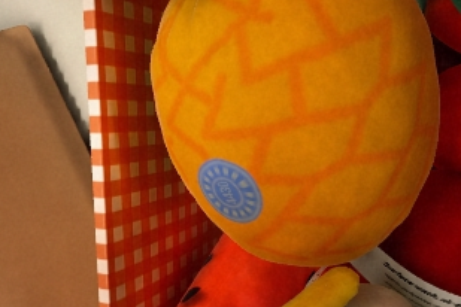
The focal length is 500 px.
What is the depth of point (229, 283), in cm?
19.0
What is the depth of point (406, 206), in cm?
14.5
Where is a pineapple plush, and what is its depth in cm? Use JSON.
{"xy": [296, 102], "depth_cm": 11.7}
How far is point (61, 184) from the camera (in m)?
0.259
